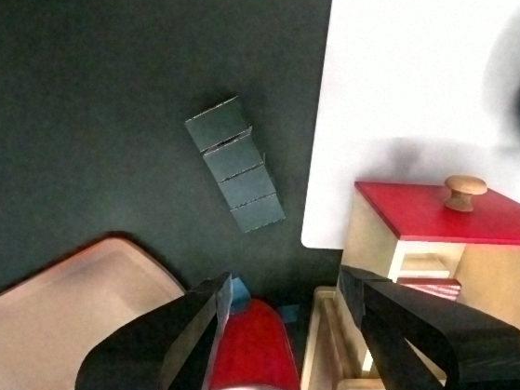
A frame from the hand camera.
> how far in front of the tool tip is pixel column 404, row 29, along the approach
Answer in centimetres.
9.9
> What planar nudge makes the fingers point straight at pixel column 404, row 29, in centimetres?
right 8.6, then up 12.4
